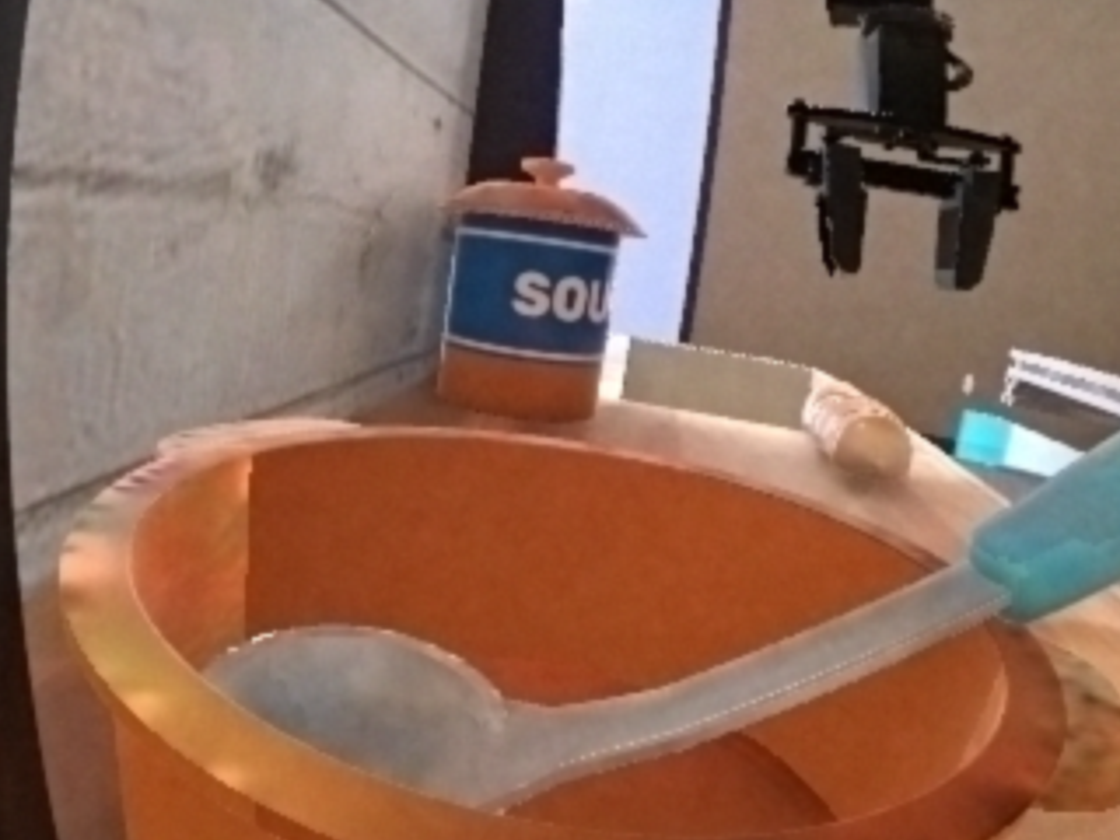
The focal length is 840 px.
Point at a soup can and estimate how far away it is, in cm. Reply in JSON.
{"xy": [530, 337], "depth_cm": 29.8}
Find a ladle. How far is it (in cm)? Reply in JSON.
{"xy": [397, 722], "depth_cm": 8.8}
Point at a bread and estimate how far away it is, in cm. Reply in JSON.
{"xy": [876, 439], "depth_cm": 26.5}
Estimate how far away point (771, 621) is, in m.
0.101
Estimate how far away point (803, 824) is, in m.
0.086
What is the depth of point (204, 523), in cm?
8.6
